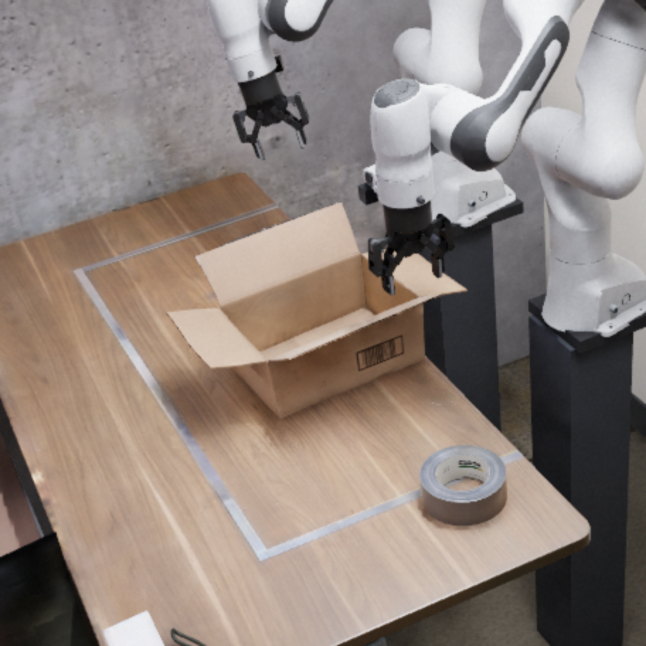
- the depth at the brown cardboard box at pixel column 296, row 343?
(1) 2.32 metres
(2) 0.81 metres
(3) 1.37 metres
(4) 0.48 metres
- 1
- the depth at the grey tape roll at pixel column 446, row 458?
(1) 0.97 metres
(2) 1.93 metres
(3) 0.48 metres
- 2
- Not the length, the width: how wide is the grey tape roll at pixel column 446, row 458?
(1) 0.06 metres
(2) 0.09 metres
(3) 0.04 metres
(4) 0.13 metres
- 4
